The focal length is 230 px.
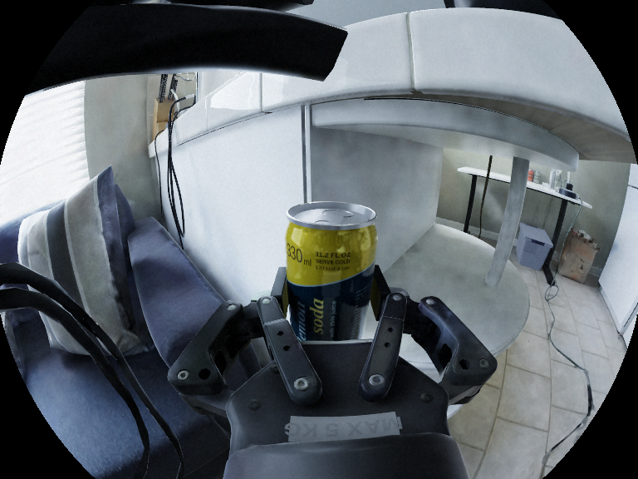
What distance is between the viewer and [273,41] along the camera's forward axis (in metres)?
0.017

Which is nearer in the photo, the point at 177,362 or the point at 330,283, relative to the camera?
the point at 177,362

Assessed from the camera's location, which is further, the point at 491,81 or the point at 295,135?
the point at 295,135

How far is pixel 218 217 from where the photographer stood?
39.3 centimetres

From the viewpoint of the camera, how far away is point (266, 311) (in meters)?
0.108

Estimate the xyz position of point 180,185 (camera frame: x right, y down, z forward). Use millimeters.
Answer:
(-399, -154, 554)

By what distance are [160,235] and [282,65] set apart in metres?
0.760

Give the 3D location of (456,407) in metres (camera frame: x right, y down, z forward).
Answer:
(0.308, 0.375, 0.340)

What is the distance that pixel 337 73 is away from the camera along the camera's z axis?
134 mm

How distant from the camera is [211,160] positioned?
348 millimetres

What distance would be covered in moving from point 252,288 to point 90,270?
1.227 ft

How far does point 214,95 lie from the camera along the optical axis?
0.253 meters

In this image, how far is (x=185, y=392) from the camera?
63 mm

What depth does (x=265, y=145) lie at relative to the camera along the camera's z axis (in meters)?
0.233

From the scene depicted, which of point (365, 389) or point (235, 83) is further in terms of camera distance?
point (235, 83)

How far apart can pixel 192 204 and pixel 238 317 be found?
1.653 feet

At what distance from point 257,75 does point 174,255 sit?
462 mm
